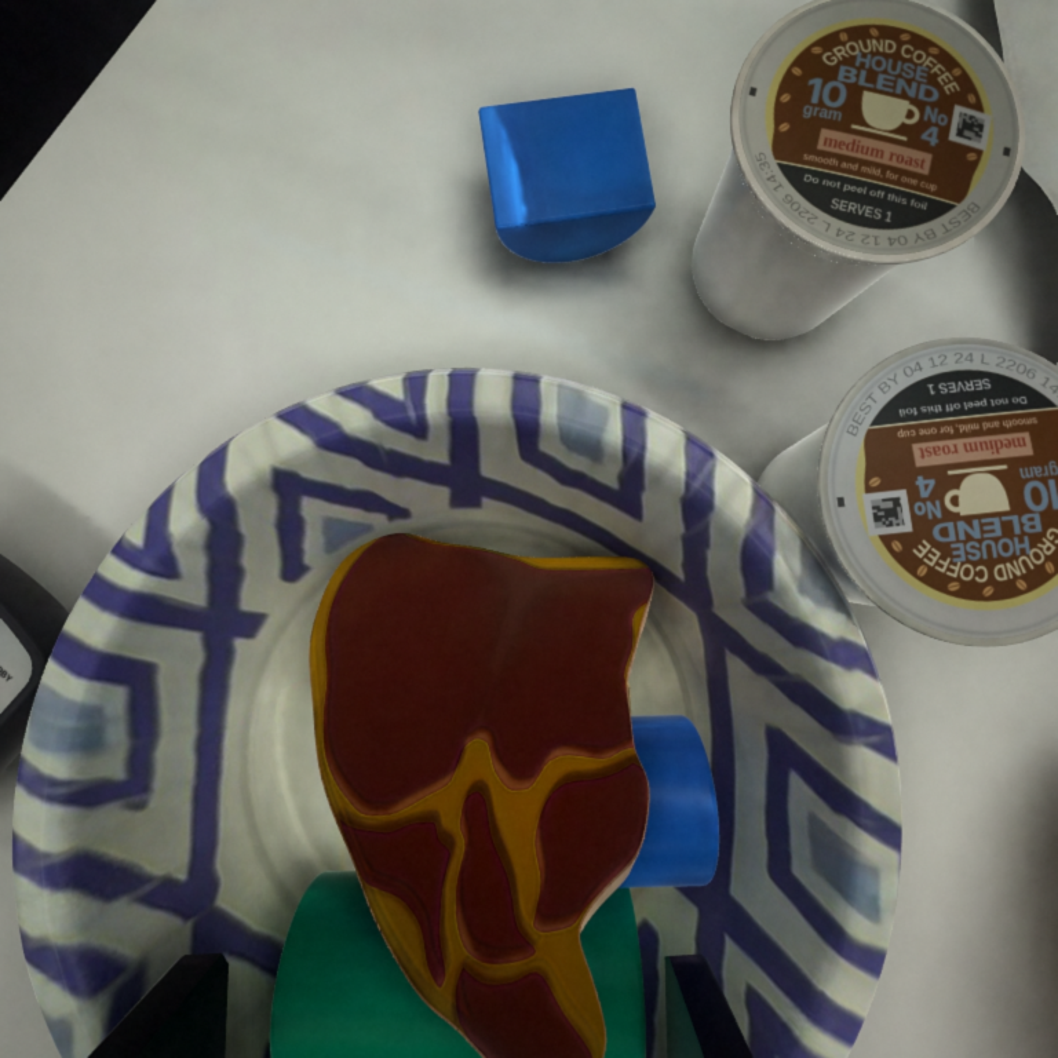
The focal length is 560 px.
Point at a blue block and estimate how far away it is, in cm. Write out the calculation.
Pixel: (575, 178)
Endpoints: (490, 189), (648, 166)
Size in the image = √((648 - 490)² + (189 - 166)²) = 160 px
Actual size ≈ 3.5 cm
Depth = focal length × actual size / size in the image = 560 × 3.5 / 160 = 12.2 cm
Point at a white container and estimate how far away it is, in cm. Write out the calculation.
Pixel: (788, 230)
Endpoints: (767, 30), (899, 264)
Size in the image = √((899 - 767)² + (264 - 30)²) = 269 px
Actual size ≈ 4.7 cm
Depth = focal length × actual size / size in the image = 560 × 4.7 / 269 = 9.8 cm
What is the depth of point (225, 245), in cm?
14.0
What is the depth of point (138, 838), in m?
0.10
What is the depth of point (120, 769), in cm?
10.0
